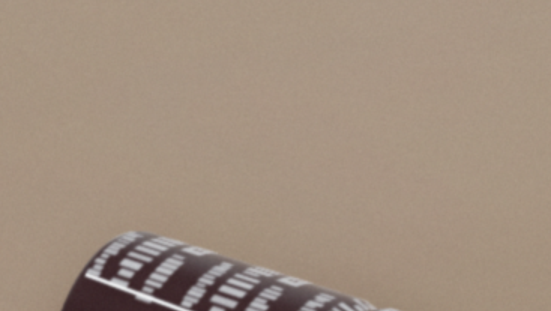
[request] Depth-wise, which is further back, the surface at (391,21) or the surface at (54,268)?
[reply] the surface at (391,21)
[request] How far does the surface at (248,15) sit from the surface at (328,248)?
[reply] 8.5 centimeters
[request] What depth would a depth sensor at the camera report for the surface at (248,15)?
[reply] 40.8 centimeters
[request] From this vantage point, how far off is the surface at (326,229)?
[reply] 34.1 centimeters
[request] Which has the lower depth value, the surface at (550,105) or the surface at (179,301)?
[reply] the surface at (179,301)
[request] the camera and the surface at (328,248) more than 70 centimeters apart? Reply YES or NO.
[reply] NO
